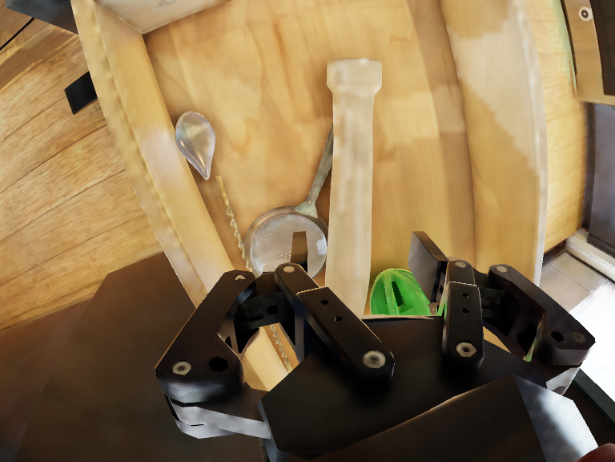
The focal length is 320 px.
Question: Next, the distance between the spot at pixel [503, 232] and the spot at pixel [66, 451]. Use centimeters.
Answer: roughly 57.0 centimeters

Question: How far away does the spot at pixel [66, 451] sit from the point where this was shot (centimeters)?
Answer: Roughly 25.3 centimeters.

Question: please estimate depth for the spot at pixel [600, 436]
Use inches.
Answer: That's 6.4 inches.

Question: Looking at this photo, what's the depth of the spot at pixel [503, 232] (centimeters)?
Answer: I'd estimate 26.0 centimeters.

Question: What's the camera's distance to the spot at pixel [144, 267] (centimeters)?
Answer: It's 70.2 centimeters away.

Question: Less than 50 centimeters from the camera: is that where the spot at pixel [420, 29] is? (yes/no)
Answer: yes

